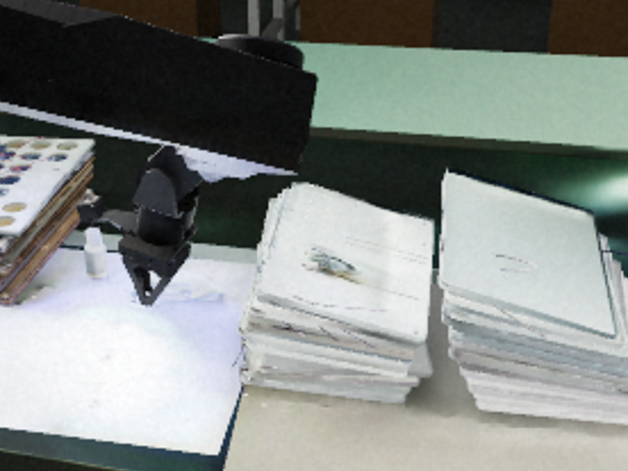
**Is pixel column 119, row 431 out past 3000 mm from the camera?
[A] No [B] Yes**
A

**What's the camera depth reading for pixel column 98, row 392?
[A] 2578 mm [B] 1219 mm**
B

**How much extra depth does pixel column 192, row 358 have over pixel column 124, row 58?
[A] 448 mm [B] 266 mm**
A

**what depth is pixel column 506, row 412 at
[A] 305 mm [B] 1192 mm [C] 757 mm [D] 481 mm**
B

**How much distance separates the camera from pixel column 401, row 444?
[A] 1141 mm [B] 631 mm [C] 2064 mm [D] 349 mm**
A

**Between pixel column 481, row 271 and pixel column 401, row 444, what's the distance?
[A] 343 mm [B] 582 mm [C] 202 mm [D] 987 mm**
C

